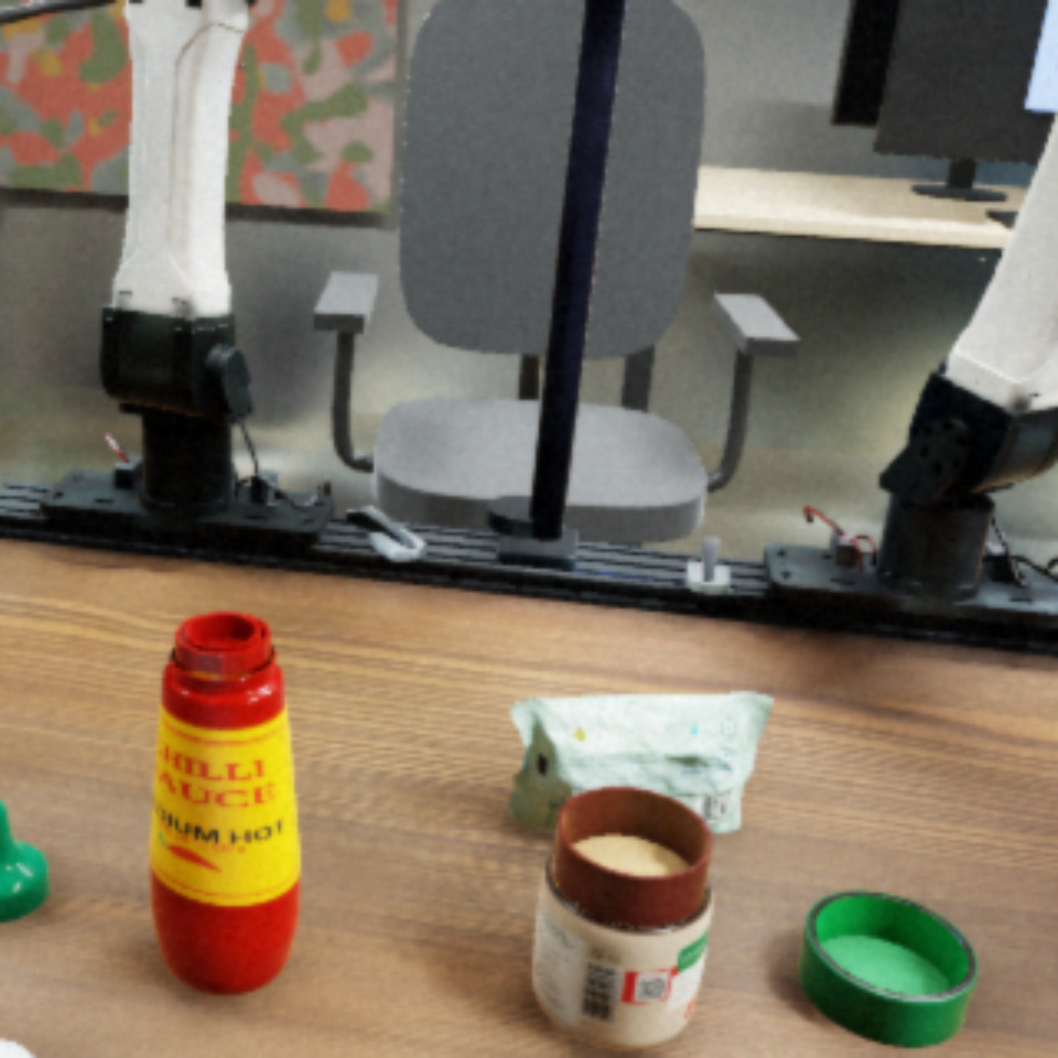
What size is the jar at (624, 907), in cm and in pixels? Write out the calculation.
Physical size ≈ 10.0 cm
Edge pixels: (607, 1047), (639, 786)
Size in the image = √((639 - 607)² + (1047 - 786)²) = 263 px
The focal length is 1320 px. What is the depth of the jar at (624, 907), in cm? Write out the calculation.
Depth = focal length × physical size / size in the image = 1320 × 10.0 / 263 = 50.2 cm
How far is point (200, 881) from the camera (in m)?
0.50
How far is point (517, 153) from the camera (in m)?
2.04
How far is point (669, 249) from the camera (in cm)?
206.5
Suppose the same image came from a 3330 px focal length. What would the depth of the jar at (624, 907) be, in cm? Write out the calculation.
Depth = focal length × physical size / size in the image = 3330 × 10.0 / 263 = 126.6 cm
